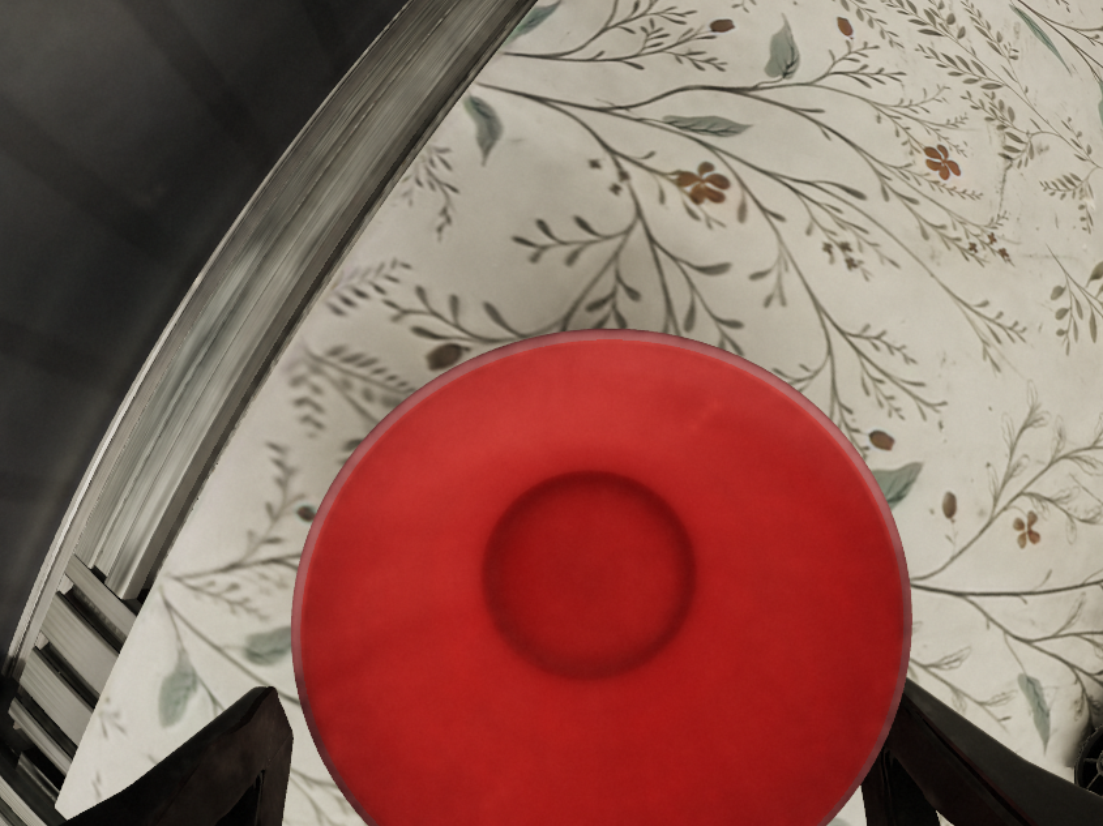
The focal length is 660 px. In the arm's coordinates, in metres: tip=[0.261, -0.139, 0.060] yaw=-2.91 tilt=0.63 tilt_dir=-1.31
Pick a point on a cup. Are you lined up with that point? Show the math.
Cup: pixel (696, 596)
Going straight down, the gripper lands at: (573, 642)
Gap right in the image ≈ 0.032 m
Gap up in the image ≈ 0.011 m
Image right, in the arm's axes = (cos(yaw), sin(yaw)) = (cos(-2.91), sin(-2.91)) = (-0.973, -0.230)
Image up, in the arm's axes = (-sin(yaw), cos(yaw)) = (0.230, -0.973)
Move = gap right · image right + gap up · image up = 0.032 · (-0.973, -0.230) + 0.011 · (0.230, -0.973) = (-0.029, -0.018) m
Target = tip + move = (0.261, -0.139) + (-0.029, -0.018) = (0.232, -0.157) m
Length of the move = √((-0.029)² + (-0.018)²) = 0.034 m
Lined up (within 0.02 m)? 0.034 ≥ 0.02, so no
